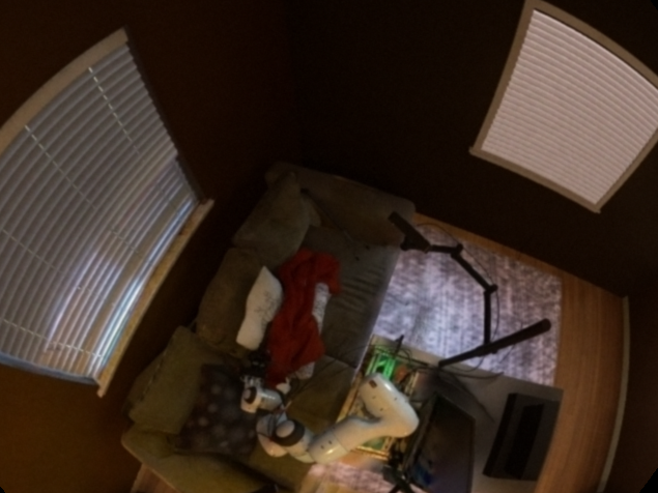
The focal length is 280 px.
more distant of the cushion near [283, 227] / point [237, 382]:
cushion near [283, 227]
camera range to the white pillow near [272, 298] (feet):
4.6
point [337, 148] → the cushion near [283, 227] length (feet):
3.6
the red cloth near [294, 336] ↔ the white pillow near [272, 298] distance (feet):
0.8
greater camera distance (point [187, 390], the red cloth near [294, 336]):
red cloth near [294, 336]
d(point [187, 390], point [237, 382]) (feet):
0.9
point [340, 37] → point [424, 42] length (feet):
1.7
